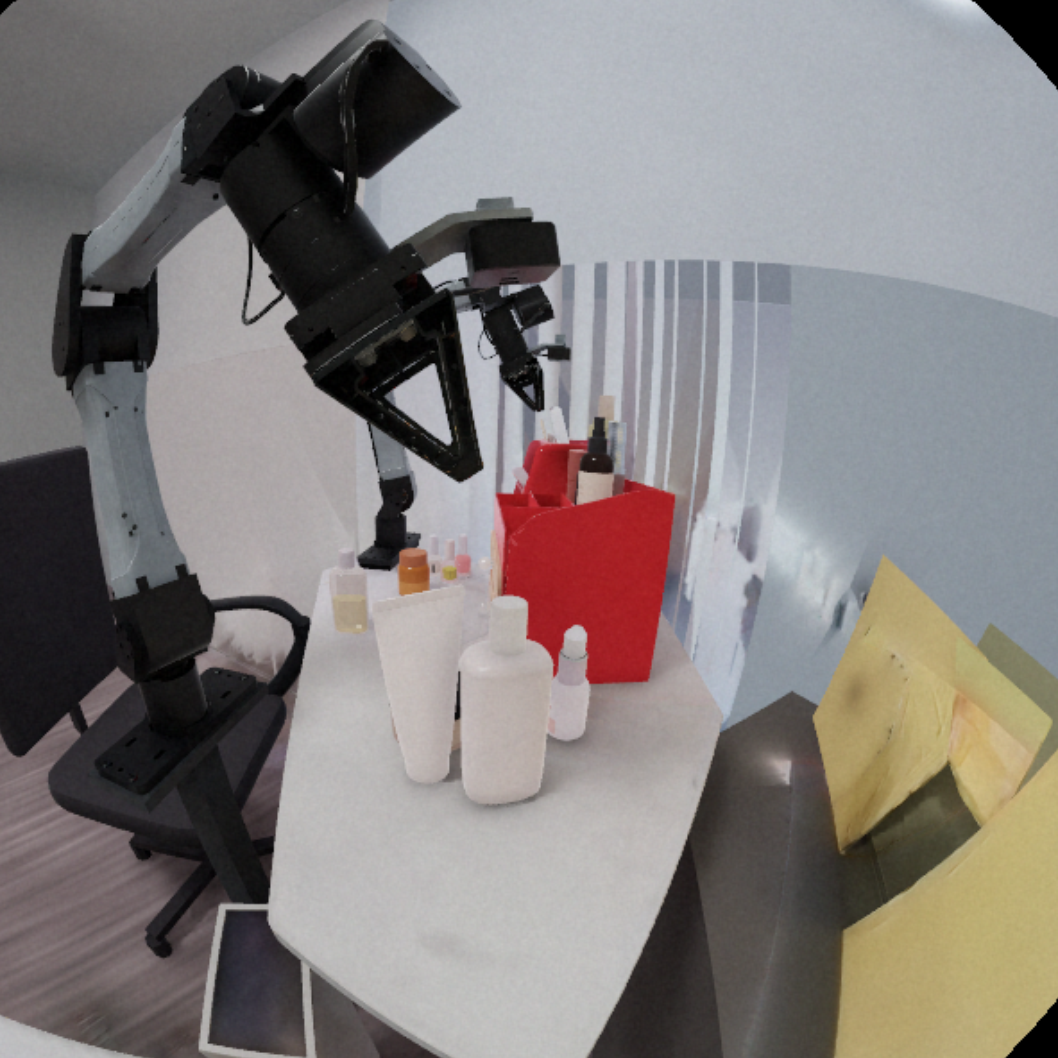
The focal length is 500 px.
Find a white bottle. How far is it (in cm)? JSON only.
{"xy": [489, 747], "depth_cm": 34.0}
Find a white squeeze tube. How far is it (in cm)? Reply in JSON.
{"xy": [426, 677], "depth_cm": 35.9}
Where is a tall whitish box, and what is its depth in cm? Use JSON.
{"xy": [278, 1037], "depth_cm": 24.2}
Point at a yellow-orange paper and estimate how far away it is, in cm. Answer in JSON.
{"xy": [980, 759], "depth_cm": 25.7}
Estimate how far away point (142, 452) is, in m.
0.338
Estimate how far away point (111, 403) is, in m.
0.312
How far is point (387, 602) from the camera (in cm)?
34.0
